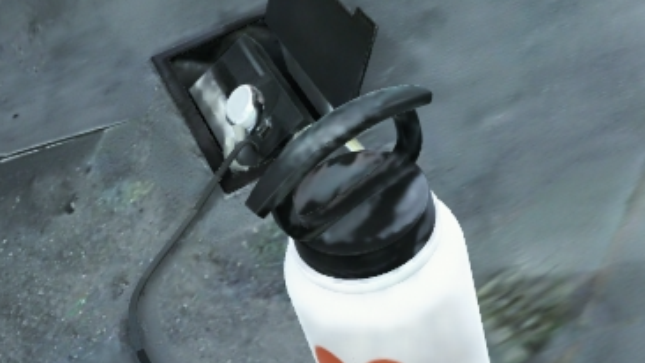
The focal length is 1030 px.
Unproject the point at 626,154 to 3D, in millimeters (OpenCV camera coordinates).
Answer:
(235, -21, 784)

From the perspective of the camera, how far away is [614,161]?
78.2 centimetres

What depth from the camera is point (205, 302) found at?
0.779 meters

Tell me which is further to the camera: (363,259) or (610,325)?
(610,325)

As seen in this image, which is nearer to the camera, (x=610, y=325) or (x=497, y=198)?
(x=610, y=325)

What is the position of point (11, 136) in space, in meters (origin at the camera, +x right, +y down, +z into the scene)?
(-0.286, -0.042, 0.983)

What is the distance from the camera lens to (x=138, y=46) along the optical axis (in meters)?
1.043

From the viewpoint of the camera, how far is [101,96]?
0.997 m

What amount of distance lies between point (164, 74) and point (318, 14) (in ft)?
0.545

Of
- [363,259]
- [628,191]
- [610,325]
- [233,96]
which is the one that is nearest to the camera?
[363,259]

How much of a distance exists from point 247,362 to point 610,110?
352 millimetres

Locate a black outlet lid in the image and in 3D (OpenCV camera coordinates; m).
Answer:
(342, 41), at (0.018, -0.120, 0.889)

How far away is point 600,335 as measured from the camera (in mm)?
673

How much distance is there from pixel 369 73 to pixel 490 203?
0.675 ft

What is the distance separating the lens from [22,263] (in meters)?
0.857

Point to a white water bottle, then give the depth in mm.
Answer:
(399, 337), 484 mm

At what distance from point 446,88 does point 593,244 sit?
22.0cm

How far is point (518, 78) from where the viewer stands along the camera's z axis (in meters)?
0.876

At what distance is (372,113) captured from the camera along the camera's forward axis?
1.480ft
